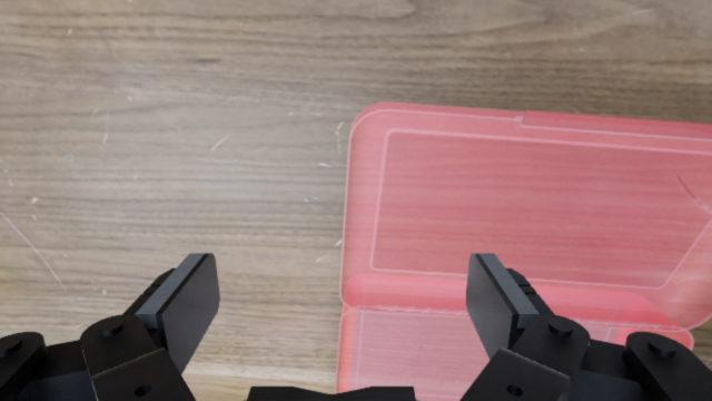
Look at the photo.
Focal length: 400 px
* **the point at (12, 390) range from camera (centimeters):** 7.6
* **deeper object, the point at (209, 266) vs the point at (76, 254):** point at (76, 254)
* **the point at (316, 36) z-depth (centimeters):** 22.0
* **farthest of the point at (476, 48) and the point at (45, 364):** point at (476, 48)
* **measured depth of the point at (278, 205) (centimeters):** 25.3
